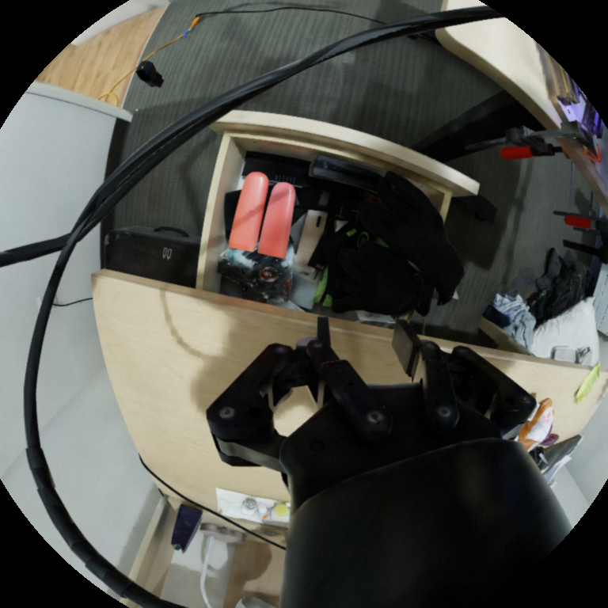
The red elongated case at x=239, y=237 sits 24 cm from the gripper's fingertips.
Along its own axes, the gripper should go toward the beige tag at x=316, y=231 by 3 cm to the left and 6 cm up.
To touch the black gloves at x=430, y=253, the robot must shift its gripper 11 cm to the right, 4 cm up and 13 cm forward.
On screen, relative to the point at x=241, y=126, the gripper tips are lower.
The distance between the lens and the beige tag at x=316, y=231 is 36 cm.
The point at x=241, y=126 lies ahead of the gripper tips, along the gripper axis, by 15 cm.
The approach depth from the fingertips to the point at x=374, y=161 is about 17 cm.
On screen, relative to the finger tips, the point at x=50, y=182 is higher.
